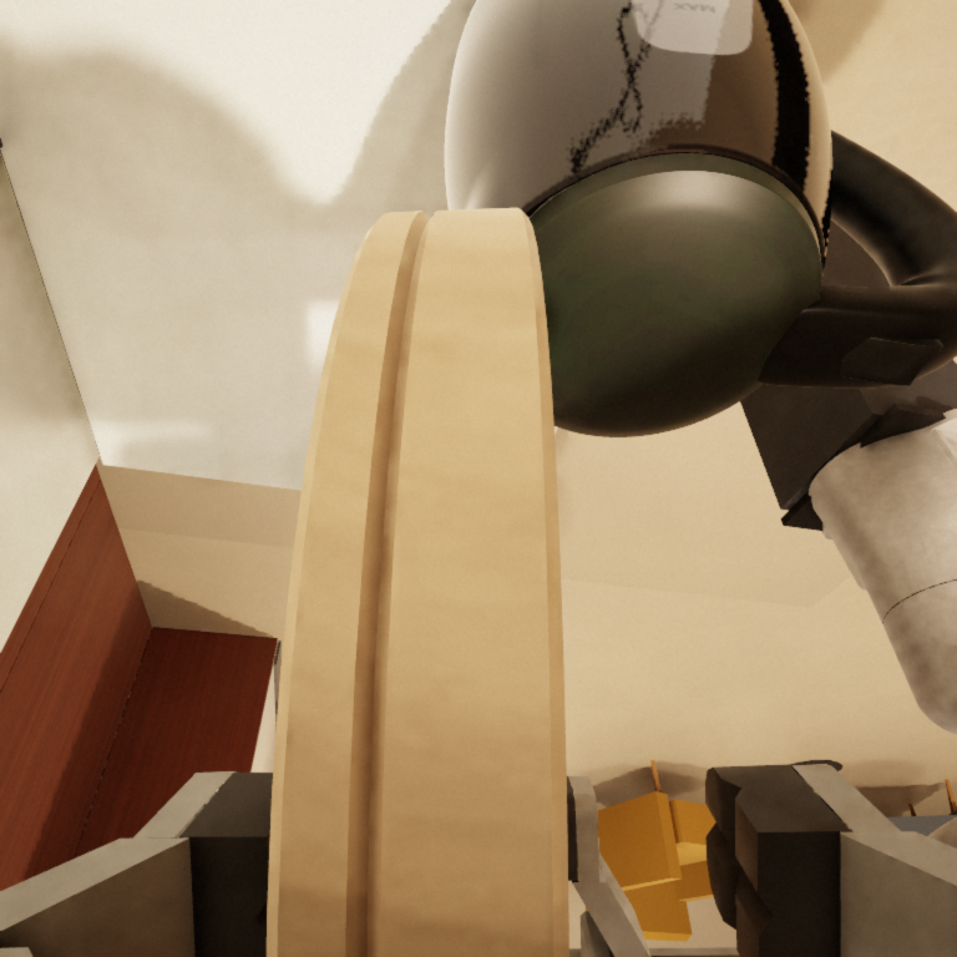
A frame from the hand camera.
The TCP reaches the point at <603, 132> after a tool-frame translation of 0.03 m to the right, 0.14 m up and 0.10 m forward.
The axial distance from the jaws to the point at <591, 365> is 0.13 m.
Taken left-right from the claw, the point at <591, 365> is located 0.03 m to the right.
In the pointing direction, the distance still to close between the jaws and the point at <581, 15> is 0.13 m.
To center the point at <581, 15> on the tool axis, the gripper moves 0.02 m to the right and 0.19 m up.
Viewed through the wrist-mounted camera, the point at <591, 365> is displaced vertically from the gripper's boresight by 0.08 m up.
